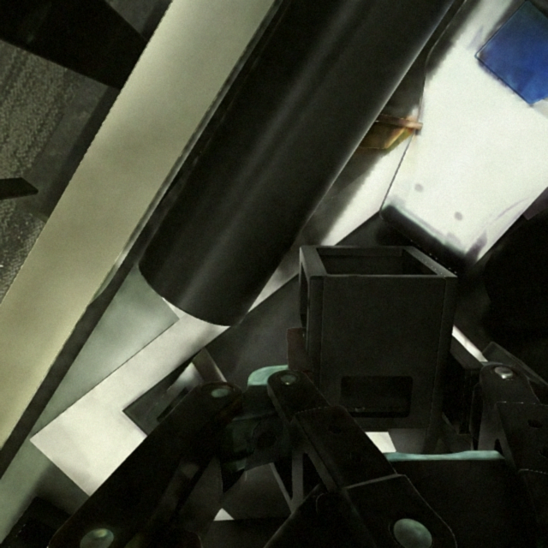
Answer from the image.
Prompt: Checking: how far is the black roller near (332, 88) from my camera right now (cm)?
Response: 12.8

Prompt: The point at (265, 252): more than 8 centimeters from the lens or not? (Y/N)
Response: Y

Prompt: Say whether the point at (416, 48) is located less than 30 centimeters from the camera that shot this. (Y/N)
Response: Y

Prompt: Where along the depth axis is the point at (214, 337), counting from the camera (cm)?
Response: 19.0

Prompt: Estimate the camera's range to the point at (45, 462). In cm, please.
Response: 20.7

Prompt: How far does the point at (118, 122) lie from the point of view of this shot (cm)?
Response: 9.8

